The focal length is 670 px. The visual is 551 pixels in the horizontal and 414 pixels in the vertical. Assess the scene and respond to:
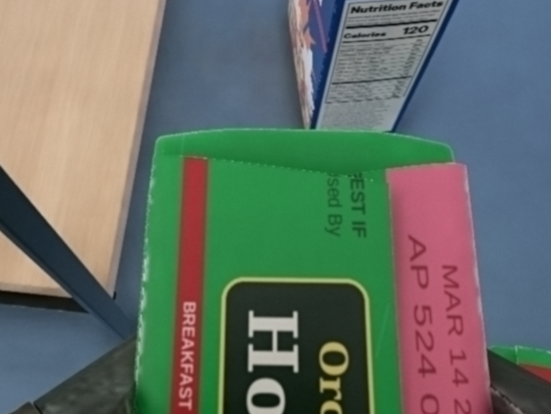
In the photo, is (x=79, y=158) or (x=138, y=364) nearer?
(x=138, y=364)

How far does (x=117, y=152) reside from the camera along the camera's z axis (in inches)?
10.53

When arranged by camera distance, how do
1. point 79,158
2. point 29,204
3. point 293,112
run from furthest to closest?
point 293,112
point 79,158
point 29,204

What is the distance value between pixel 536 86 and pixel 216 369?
302 millimetres

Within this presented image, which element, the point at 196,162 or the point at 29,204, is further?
the point at 29,204

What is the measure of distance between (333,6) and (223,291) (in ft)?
0.54

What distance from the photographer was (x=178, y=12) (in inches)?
13.57

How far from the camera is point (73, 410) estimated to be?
0.241 feet

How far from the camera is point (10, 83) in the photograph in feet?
0.91

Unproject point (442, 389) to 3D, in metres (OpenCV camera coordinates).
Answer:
(0.020, 0.022, 0.083)

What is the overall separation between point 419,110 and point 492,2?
0.255 ft

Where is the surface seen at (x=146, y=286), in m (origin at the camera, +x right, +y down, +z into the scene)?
(-0.017, 0.010, 0.086)

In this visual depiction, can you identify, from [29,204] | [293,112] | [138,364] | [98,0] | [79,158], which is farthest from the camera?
[293,112]

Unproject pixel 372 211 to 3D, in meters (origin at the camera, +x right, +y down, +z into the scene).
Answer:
(0.013, 0.001, 0.090)

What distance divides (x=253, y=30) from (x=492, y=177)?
0.14m

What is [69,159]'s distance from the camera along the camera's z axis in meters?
0.27

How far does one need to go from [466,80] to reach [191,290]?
284 mm

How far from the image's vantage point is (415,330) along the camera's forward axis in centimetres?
8.6

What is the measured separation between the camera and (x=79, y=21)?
28.8 cm

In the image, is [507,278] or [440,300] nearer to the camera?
[440,300]

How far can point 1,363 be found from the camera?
0.920 ft

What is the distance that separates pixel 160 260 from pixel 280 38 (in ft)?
0.89

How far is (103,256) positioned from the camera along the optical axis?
253 mm
